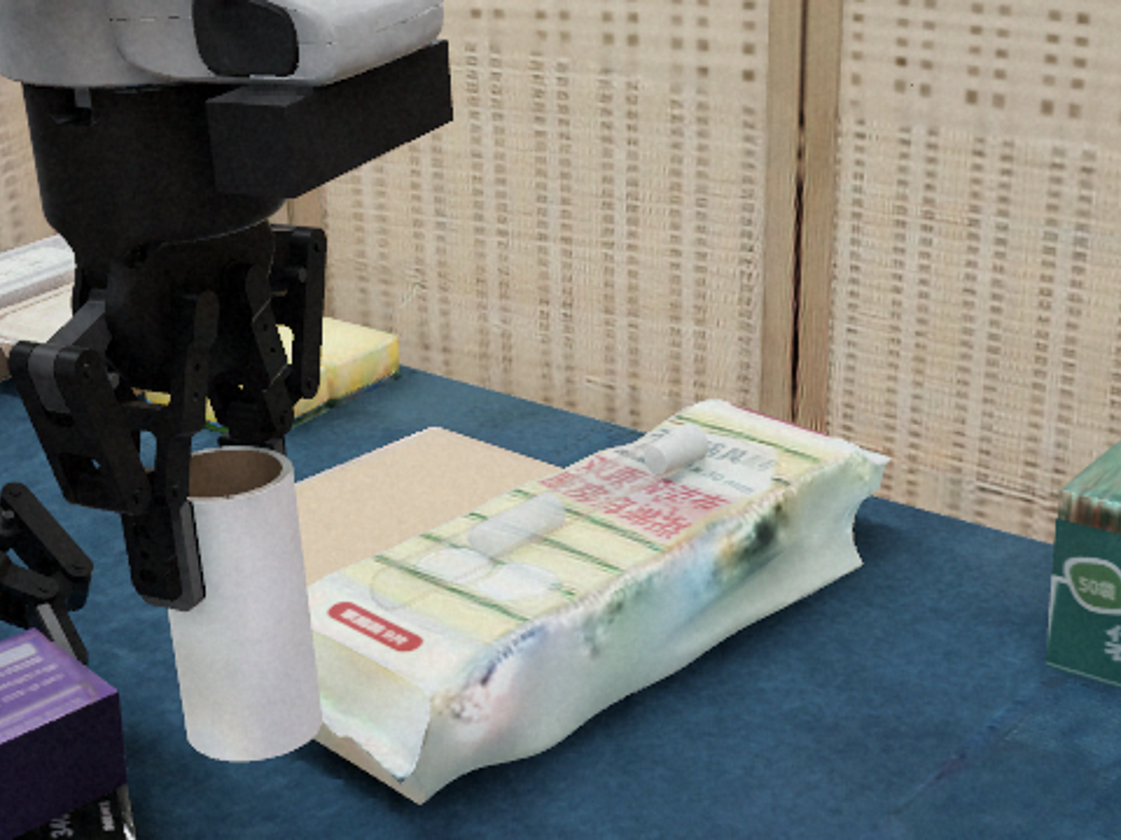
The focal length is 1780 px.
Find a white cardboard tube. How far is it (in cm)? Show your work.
Position in the image: (265, 682)
Opposite edges: (219, 448), (257, 760)
Size in the image = sqrt((257 - 219)**2 + (760 - 448)**2) = 314 px
Actual size ~ 10.6 cm
Depth = focal length * actual size / size in the image = 1780 * 10.6 / 314 = 60.1 cm
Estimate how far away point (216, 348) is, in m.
0.563
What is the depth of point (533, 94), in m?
1.521
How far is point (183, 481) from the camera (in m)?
0.554
